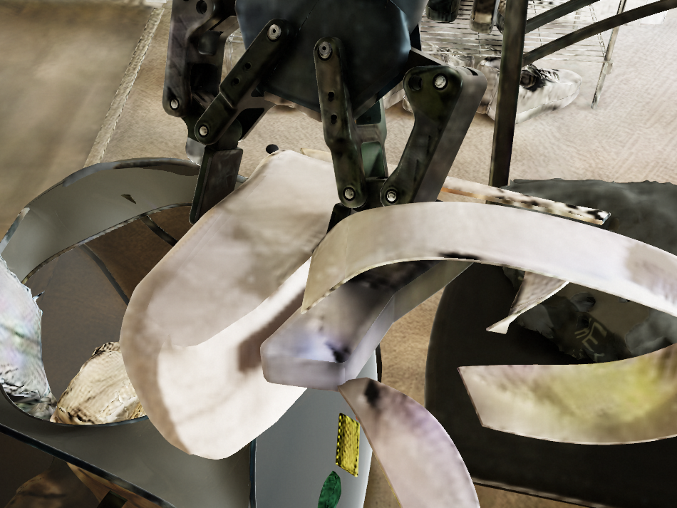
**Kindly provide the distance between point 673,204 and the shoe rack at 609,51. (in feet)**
around 3.7 ft

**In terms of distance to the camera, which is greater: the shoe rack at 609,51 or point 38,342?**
the shoe rack at 609,51

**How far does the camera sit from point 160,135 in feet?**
around 6.2 ft

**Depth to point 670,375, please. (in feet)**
around 1.1 ft

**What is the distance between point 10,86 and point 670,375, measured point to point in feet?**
around 6.6 ft

